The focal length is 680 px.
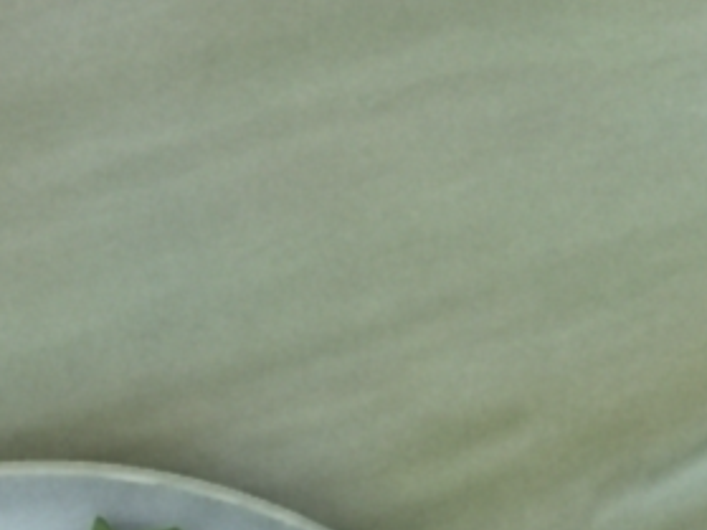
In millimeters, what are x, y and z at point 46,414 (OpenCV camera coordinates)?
(-67, 33, 136)

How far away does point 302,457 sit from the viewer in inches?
6.01

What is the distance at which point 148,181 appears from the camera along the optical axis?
14.0 cm

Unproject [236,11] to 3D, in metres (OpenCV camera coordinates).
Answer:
(-0.023, -0.057, 0.143)

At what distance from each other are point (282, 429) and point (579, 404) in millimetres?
81

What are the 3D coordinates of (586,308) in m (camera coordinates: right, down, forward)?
(0.062, 0.009, 0.172)

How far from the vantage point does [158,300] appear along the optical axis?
0.464 ft

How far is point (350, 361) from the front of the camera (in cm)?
15.4

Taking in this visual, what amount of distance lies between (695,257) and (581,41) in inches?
2.64

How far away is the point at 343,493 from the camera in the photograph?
0.156 meters

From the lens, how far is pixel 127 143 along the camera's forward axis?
138 millimetres

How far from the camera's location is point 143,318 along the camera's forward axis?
14.1 centimetres

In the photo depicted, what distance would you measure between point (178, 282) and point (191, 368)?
19 mm

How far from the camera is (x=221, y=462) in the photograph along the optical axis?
0.147 m

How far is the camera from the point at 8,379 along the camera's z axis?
0.133 meters
